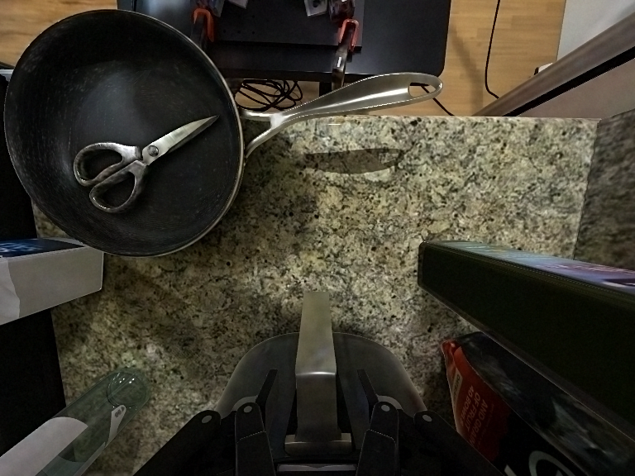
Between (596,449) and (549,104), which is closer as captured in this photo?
(596,449)

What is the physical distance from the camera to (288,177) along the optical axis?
10.61 inches

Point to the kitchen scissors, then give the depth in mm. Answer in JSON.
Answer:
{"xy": [142, 157], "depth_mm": 260}

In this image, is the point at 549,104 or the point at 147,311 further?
the point at 549,104

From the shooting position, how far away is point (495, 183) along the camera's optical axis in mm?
271

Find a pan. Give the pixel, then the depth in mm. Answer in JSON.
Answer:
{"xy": [71, 83], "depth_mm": 243}

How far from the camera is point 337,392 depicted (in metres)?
0.184

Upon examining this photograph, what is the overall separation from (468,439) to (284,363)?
249 millimetres

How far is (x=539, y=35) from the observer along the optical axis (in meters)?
1.067

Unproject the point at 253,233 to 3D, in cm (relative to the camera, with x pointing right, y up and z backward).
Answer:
(-9.4, 0.7, -28.0)

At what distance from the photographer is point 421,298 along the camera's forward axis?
292 millimetres

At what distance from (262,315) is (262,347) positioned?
0.049m

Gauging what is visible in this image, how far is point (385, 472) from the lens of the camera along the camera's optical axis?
0.064 m

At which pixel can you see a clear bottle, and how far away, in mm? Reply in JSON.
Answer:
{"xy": [100, 424], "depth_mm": 240}

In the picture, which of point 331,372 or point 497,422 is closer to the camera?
point 331,372

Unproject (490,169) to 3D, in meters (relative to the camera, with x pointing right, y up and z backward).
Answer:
(0.244, 0.096, -0.268)

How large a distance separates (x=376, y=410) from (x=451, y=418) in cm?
36.6

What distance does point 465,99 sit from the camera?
110.8 cm

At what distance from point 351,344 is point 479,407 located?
0.165 metres

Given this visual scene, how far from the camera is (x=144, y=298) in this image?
0.292 meters

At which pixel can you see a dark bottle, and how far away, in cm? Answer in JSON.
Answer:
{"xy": [595, 338], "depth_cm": 10.2}
